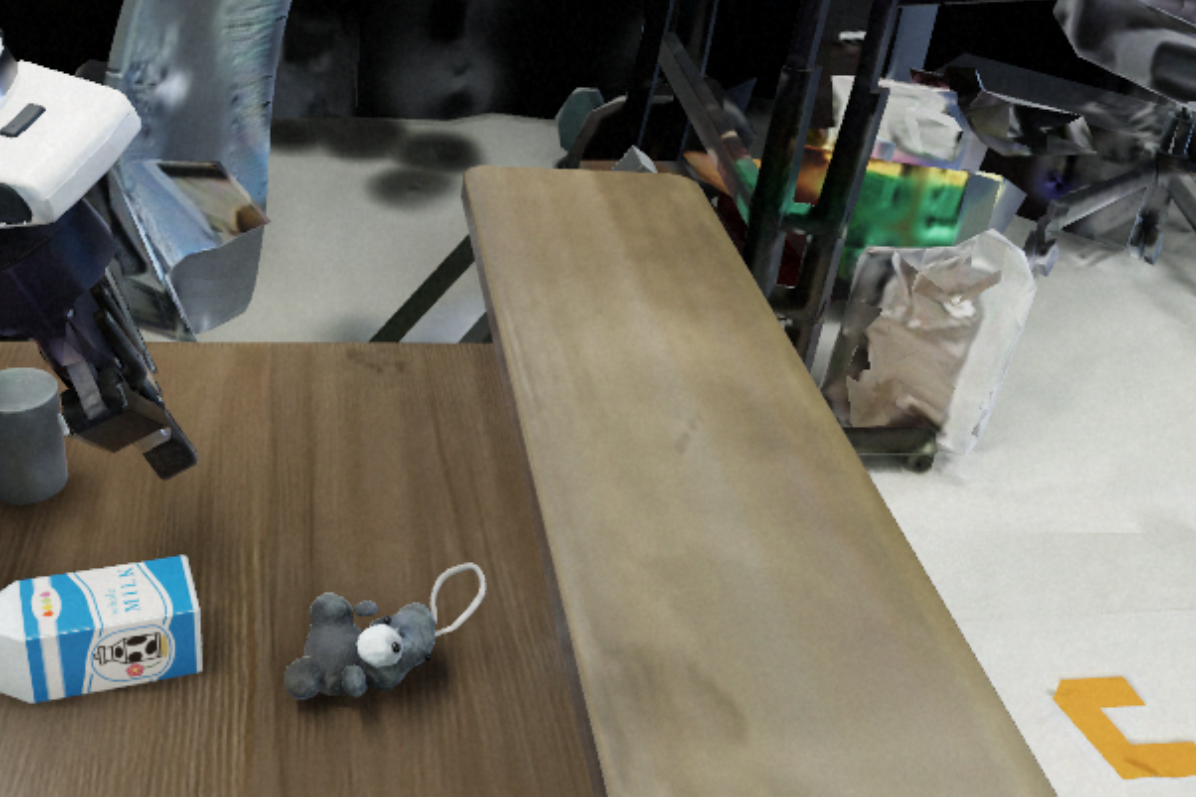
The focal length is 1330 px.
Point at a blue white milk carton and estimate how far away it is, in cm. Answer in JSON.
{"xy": [78, 648], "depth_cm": 59.0}
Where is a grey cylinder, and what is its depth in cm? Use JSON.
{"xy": [38, 474], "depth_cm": 71.0}
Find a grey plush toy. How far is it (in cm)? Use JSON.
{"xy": [328, 640], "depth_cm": 60.9}
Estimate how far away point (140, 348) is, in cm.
64.8
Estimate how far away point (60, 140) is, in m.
0.517
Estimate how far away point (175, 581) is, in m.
0.614
